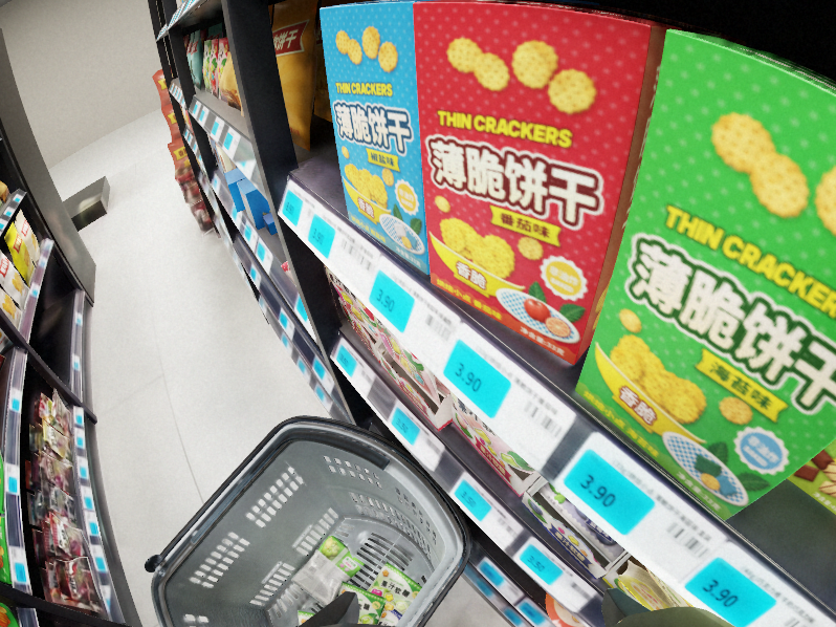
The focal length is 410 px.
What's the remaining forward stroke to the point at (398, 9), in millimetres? 36 millimetres.
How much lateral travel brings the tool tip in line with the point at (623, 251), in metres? 0.045 metres right.
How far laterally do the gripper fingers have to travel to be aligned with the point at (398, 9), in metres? 0.034 metres left.
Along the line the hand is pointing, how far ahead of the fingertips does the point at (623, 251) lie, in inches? 0.5 inches.
